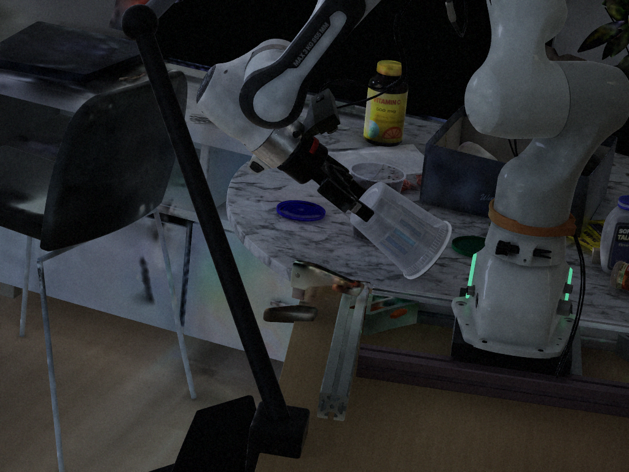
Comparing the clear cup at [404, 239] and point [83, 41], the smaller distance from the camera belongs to the clear cup at [404, 239].
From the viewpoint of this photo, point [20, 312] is 4.67m away.
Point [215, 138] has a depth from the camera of 4.23m.
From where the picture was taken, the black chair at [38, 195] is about 4.06m away.
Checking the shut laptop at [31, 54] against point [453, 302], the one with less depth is point [453, 302].
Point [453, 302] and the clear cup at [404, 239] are 0.32m apart.
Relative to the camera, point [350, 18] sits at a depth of 2.92m.
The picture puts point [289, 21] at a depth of 4.37m.
